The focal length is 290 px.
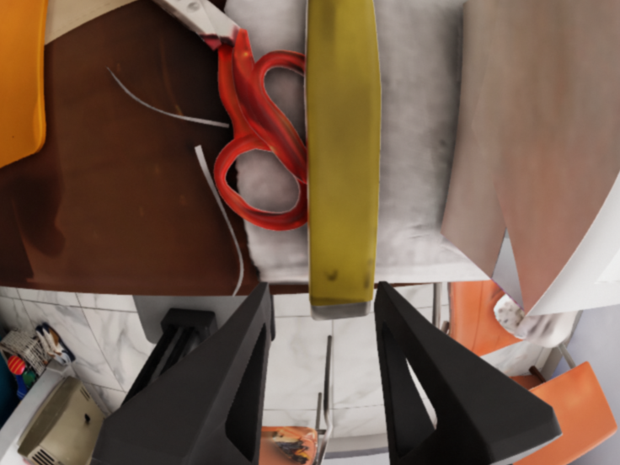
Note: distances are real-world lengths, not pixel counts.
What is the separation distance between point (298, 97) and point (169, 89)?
62 mm

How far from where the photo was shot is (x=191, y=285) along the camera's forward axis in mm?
151

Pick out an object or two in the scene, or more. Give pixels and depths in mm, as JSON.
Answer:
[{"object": "orange chair", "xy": [280, 458], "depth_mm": 698}, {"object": "red handled scissors", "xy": [243, 98], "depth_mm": 103}]

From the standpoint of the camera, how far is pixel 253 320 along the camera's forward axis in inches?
3.09

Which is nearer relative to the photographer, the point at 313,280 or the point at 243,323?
the point at 243,323

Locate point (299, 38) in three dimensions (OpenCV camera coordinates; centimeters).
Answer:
(-0.5, -8.3, 10.5)

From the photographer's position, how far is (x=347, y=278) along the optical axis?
116mm

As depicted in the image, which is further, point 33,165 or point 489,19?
point 33,165

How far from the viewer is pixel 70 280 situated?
152 mm

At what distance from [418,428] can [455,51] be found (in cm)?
15.3

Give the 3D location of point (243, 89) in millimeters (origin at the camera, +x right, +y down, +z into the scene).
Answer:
(-26, -56, 102)

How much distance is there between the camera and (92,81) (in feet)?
0.365

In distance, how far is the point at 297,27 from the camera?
10.4cm

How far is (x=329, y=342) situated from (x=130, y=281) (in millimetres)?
1009

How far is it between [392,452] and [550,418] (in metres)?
0.060

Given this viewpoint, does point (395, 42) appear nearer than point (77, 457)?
Yes

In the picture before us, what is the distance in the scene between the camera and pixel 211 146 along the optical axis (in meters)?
0.126

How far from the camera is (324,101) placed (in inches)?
3.92
